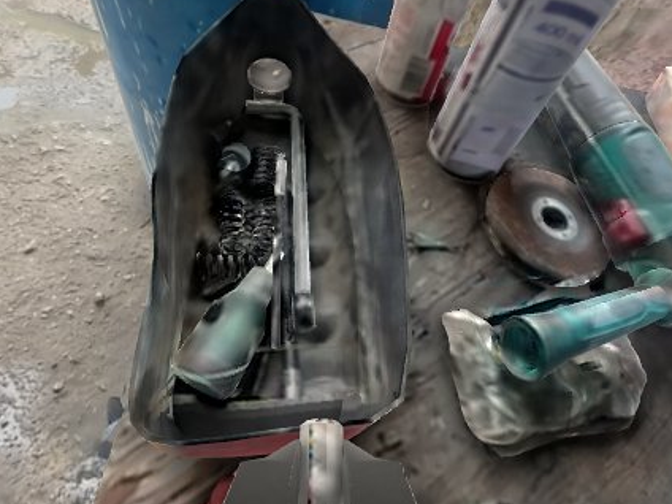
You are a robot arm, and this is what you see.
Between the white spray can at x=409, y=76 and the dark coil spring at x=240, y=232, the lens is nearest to the dark coil spring.
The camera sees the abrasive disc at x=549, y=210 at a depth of 14.5 inches.
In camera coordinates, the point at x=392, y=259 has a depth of 10.1 inches.
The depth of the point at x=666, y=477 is 11.3 inches.
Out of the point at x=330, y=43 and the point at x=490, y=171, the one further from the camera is the point at x=490, y=171.
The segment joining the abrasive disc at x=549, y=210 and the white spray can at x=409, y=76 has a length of 6.2 inches.
